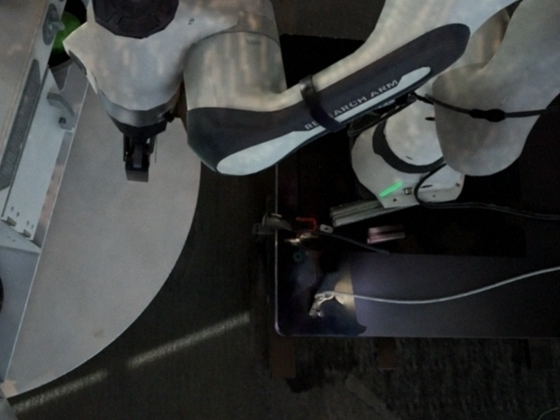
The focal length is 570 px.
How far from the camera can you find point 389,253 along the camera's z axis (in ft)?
3.589

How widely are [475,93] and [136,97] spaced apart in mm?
403

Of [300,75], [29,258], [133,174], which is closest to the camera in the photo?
[133,174]

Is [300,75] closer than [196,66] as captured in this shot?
No

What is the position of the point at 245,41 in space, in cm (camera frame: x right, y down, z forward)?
(-3.1, -14.9, 50.3)

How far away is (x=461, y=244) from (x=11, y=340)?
861 mm

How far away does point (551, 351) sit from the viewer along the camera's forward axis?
77.45 inches

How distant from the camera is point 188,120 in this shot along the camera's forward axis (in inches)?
20.32

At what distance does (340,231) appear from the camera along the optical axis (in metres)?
1.075

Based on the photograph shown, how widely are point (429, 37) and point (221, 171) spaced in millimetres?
217

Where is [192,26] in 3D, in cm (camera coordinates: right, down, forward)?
(-7.4, -15.6, 48.3)

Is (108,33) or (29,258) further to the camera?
(29,258)

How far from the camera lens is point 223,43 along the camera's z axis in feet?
1.643

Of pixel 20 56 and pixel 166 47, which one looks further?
pixel 20 56

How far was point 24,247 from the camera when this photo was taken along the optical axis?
100.6cm

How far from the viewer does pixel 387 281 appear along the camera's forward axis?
108.0 centimetres

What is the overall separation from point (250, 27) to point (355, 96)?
0.123 metres

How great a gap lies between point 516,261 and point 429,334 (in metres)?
0.239

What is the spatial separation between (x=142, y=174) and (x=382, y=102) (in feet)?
1.093

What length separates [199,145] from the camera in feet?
1.656

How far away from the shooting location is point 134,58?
475mm

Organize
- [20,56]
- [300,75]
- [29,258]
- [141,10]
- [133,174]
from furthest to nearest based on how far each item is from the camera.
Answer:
1. [300,75]
2. [29,258]
3. [20,56]
4. [133,174]
5. [141,10]

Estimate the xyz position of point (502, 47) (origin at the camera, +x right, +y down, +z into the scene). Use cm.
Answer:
(25.5, -18.6, 65.7)
